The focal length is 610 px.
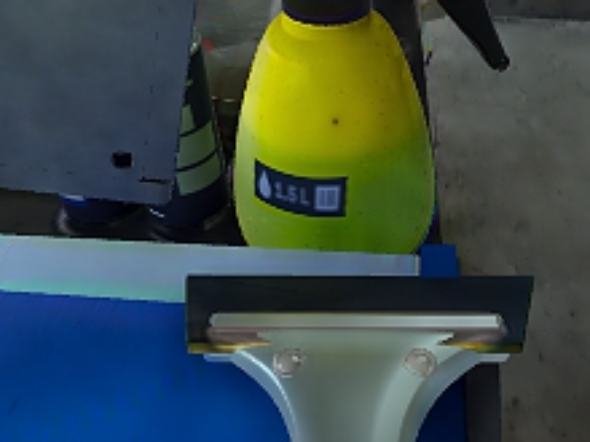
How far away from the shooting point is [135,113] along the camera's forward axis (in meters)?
0.122

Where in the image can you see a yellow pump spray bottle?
(331, 170)

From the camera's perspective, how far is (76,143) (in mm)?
125

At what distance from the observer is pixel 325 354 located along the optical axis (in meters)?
0.174

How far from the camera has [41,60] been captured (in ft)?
0.374

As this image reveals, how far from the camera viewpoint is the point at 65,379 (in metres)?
0.206

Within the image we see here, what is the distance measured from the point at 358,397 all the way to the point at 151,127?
85 mm

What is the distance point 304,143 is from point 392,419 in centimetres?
21.9

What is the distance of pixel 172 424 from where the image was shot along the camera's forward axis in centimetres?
19.1

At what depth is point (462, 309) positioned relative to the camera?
0.192 metres

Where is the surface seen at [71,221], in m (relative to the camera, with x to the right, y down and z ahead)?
(-0.170, -0.001, 0.507)

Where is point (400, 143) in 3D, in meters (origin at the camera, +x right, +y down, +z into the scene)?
(0.065, -0.047, 0.359)

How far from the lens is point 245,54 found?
0.523m
